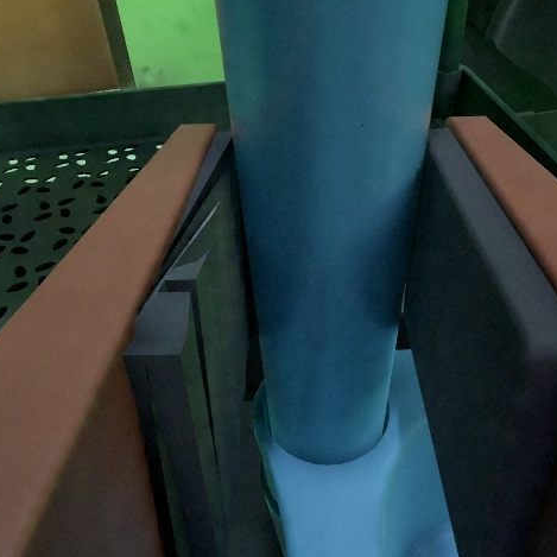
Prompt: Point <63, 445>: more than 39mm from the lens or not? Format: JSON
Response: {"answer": false}

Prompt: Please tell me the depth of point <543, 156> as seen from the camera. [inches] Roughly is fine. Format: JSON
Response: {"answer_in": 8}

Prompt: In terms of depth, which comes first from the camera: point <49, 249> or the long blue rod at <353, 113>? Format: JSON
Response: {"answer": "long blue rod at <353, 113>"}

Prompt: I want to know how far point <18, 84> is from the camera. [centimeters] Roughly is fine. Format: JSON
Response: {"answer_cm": 152}

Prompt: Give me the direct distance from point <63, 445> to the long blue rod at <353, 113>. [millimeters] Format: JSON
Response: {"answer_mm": 32}

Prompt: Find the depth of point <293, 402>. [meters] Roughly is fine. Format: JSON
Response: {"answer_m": 0.07}

